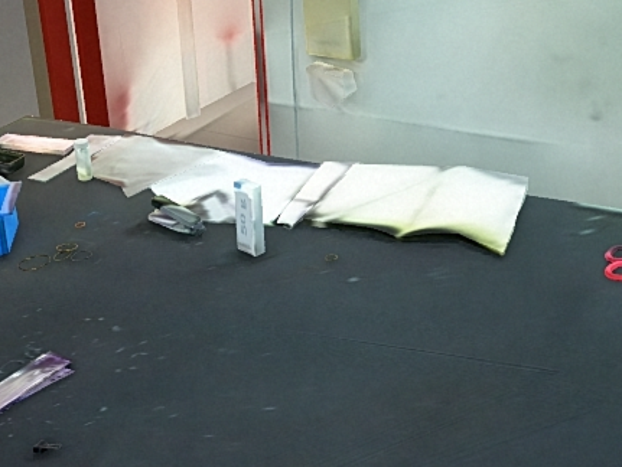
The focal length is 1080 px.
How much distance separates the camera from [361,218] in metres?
1.790

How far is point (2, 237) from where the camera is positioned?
171.9cm

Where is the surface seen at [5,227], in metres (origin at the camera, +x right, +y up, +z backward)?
(-0.493, 0.010, -1.714)

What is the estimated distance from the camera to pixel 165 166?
6.700ft

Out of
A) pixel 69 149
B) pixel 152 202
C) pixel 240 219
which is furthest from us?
pixel 69 149

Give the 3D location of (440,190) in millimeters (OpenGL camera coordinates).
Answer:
(223, 74, -1866)

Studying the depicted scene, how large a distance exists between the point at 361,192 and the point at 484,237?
260mm

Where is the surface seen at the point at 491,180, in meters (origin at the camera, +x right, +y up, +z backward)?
(0.313, 0.092, -1.884)

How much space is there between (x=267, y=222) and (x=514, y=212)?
406 mm

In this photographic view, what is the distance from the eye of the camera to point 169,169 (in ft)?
6.656

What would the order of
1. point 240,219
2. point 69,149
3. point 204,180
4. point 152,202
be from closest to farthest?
point 240,219 < point 152,202 < point 204,180 < point 69,149

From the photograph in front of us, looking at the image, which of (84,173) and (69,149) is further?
(69,149)

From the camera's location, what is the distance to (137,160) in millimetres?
2073

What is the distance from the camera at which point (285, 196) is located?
1889 mm

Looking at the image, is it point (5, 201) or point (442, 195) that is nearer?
point (5, 201)

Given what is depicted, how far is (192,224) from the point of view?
1.762m

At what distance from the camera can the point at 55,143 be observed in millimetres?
2165

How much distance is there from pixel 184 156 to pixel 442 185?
1.699ft

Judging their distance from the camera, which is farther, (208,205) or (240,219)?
(208,205)

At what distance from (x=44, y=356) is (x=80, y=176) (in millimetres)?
625

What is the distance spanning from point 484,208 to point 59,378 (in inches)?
30.19

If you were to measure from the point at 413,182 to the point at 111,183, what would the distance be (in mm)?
555

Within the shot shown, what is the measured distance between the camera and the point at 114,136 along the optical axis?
220.1 cm
